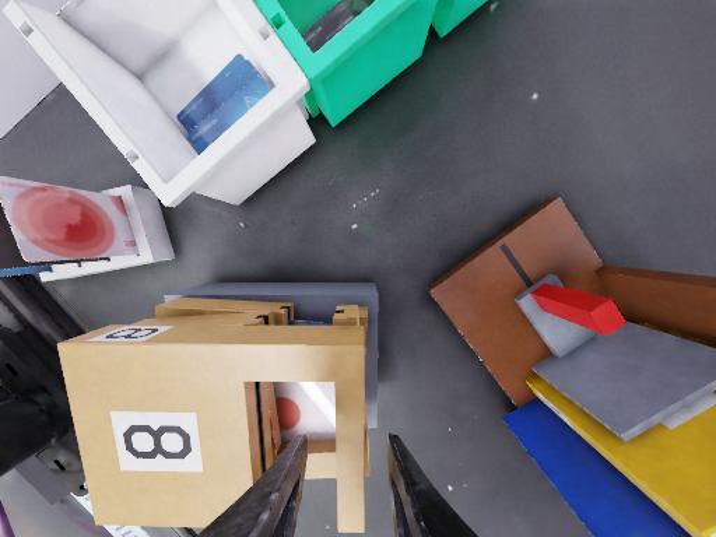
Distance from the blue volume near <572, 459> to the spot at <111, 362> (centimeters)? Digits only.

32.1

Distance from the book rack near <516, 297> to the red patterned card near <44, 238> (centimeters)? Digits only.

37.5

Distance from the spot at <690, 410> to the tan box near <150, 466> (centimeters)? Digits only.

32.9

